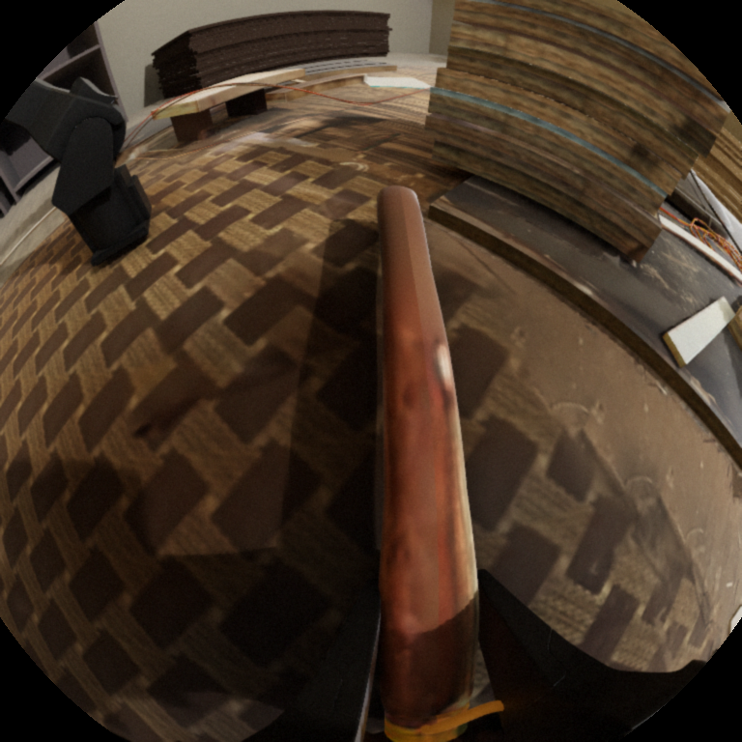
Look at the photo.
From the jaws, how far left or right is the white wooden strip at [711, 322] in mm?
right by 300
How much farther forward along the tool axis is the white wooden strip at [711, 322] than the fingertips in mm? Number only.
96
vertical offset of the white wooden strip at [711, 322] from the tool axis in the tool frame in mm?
up by 96
